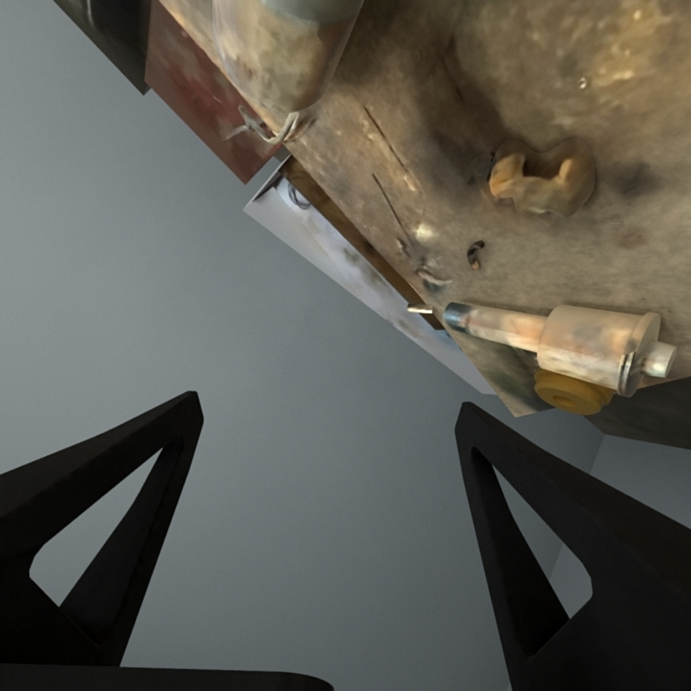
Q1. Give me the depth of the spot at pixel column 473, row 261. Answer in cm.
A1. 59.1 cm

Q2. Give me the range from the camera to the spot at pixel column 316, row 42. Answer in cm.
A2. 30.4 cm

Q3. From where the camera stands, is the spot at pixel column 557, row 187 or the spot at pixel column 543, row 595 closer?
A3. The spot at pixel column 543, row 595

